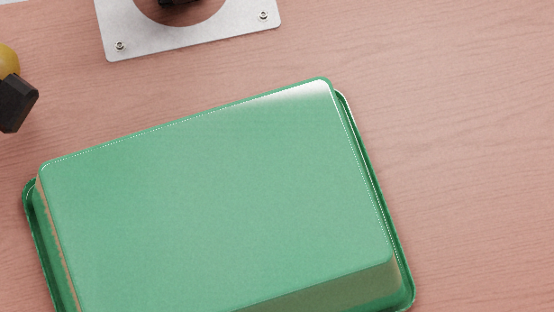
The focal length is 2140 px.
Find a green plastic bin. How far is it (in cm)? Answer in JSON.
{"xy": [222, 234], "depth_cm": 241.2}
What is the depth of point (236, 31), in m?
2.623
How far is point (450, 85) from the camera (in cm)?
259.8
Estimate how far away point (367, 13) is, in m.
2.631
